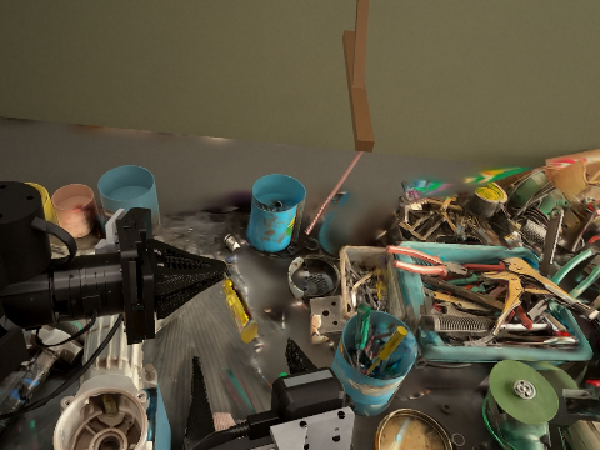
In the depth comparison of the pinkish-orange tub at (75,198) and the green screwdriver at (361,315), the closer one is the green screwdriver.
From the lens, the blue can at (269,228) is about 902 millimeters away.
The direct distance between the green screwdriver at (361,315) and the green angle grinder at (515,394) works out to 254 millimeters.
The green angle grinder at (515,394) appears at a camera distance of 700 millimeters.
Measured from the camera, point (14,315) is 364 millimeters away.
